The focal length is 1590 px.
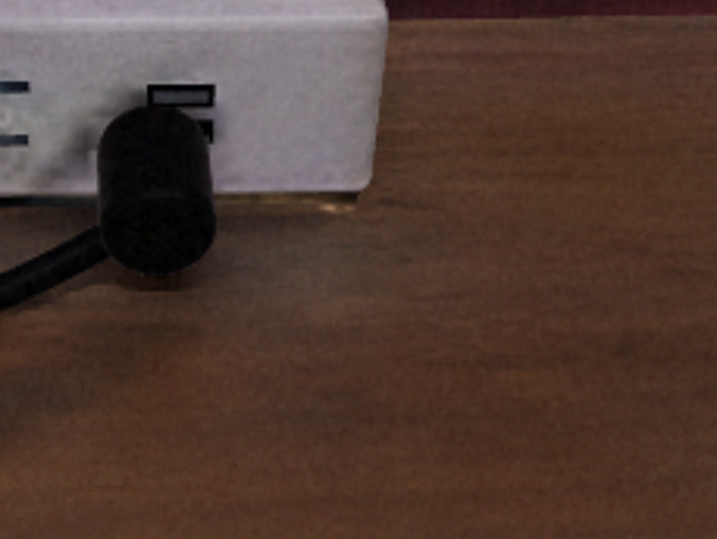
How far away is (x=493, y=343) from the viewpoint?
0.987ft

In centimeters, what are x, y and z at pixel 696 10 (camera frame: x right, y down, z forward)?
(8.5, -6.6, 41.5)

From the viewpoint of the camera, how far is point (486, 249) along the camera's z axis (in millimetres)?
320

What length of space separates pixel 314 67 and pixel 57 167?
5.5 centimetres

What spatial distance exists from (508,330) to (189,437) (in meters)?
0.066

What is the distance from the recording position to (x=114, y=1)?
0.292 m

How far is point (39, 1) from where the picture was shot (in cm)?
29.0

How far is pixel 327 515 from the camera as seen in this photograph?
26.7 cm

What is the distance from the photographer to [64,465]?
269mm

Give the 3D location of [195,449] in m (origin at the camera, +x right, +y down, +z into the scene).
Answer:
(-0.028, 0.031, 0.275)

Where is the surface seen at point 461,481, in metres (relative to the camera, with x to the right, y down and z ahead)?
(0.017, 0.036, 0.276)

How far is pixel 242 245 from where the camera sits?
31.5 centimetres

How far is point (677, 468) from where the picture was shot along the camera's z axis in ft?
0.927

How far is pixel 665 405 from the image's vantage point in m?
0.293
